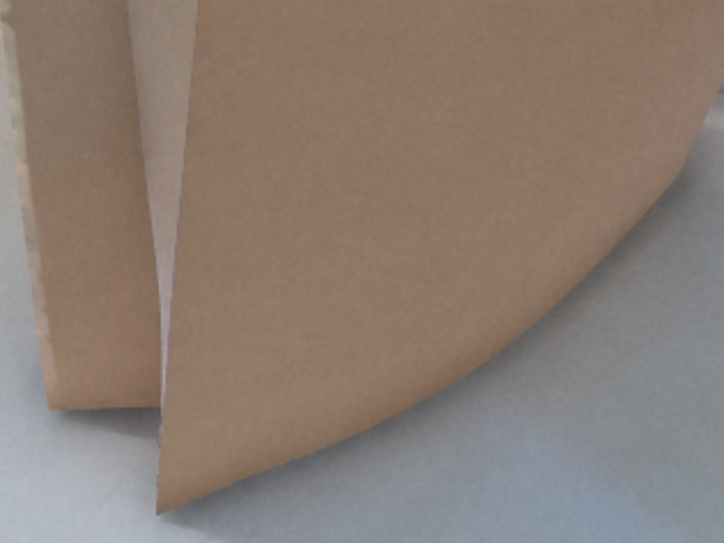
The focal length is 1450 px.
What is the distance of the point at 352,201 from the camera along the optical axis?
326mm

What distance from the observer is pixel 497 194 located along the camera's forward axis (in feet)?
1.193

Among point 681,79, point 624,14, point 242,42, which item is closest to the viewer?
point 242,42

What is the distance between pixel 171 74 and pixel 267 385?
0.115 metres

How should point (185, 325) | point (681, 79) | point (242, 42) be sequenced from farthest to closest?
1. point (681, 79)
2. point (185, 325)
3. point (242, 42)

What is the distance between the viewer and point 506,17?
312 mm

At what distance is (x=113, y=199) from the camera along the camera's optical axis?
338mm

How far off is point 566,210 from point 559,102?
53 millimetres

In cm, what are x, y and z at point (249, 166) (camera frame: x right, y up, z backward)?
(-2.3, 2.1, -29.1)

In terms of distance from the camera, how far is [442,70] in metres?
0.310

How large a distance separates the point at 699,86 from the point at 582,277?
67mm

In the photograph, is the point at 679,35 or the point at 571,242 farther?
the point at 571,242

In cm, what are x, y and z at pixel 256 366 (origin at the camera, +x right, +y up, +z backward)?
(-2.6, -2.3, -35.3)

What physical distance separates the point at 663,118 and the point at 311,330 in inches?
5.23

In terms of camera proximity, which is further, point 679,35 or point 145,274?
point 679,35

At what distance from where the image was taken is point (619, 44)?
1.178 ft

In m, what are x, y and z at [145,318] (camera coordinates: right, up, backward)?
(-0.056, -0.012, -0.376)

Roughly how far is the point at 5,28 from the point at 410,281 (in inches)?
4.69

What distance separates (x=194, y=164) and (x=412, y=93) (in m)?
0.055

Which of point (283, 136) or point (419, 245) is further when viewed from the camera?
point (419, 245)

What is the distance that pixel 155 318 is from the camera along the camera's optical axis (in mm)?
375

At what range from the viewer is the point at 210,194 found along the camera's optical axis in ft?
0.953

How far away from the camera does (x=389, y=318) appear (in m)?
0.371
